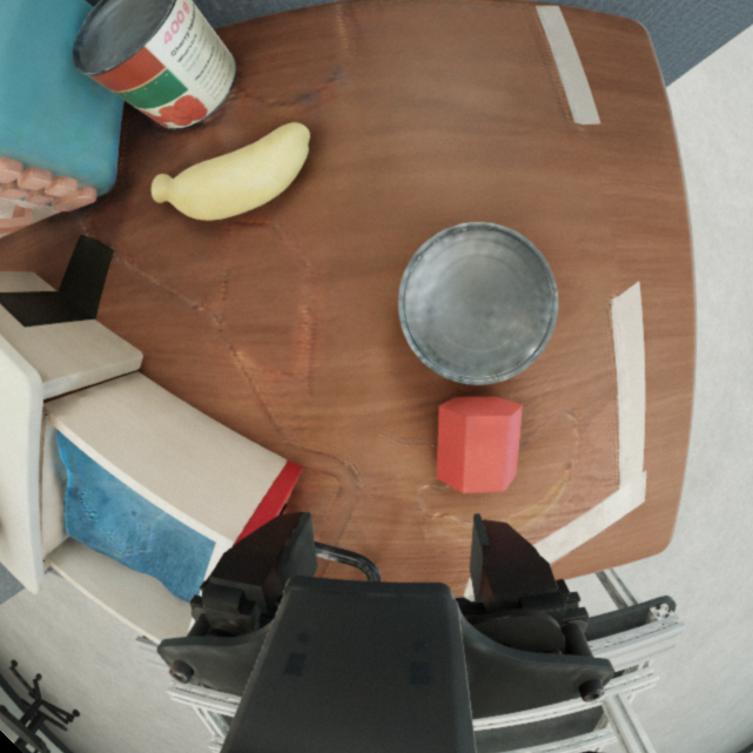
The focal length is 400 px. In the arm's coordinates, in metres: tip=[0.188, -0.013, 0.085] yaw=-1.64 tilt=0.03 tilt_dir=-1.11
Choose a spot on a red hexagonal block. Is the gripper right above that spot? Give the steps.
Red hexagonal block: at (483, 462)
Spot straight below the gripper: (397, 442)
Offset right in the picture ≈ 0.041 m
Offset up in the picture ≈ 0.003 m
Picture right, in the arm's axes = (cos(yaw), sin(yaw)) = (cos(-1.64), sin(-1.64)) = (-0.069, -0.998)
Picture up, in the arm's axes = (-sin(yaw), cos(yaw)) = (0.998, -0.069)
Move = offset right × picture right + offset up × picture up = 0.041 × (-0.069, -0.998) + 0.003 × (0.998, -0.069) = (0.000, -0.041) m
Goal = tip + move = (0.188, -0.013) + (0.000, -0.041) = (0.188, -0.054) m
Distance to move = √(0.000² + (-0.041)²) = 0.041 m
Lined up (within 0.02 m)? 0.041 ≥ 0.02, so no
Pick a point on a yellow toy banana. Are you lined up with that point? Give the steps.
Yellow toy banana: at (250, 179)
Spot straight below the gripper: (397, 442)
Offset right in the picture ≈ -0.071 m
Offset up in the picture ≈ 0.139 m
Picture right, in the arm's axes = (cos(yaw), sin(yaw)) = (cos(-1.64), sin(-1.64)) = (-0.069, -0.998)
Picture up, in the arm's axes = (-sin(yaw), cos(yaw)) = (0.998, -0.069)
Move = offset right × picture right + offset up × picture up = -0.071 × (-0.069, -0.998) + 0.139 × (0.998, -0.069) = (0.144, 0.061) m
Goal = tip + move = (0.188, -0.013) + (0.144, 0.061) = (0.332, 0.048) m
Distance to move = √(0.144² + 0.061²) = 0.156 m
Lined up (within 0.02 m)? 0.156 ≥ 0.02, so no
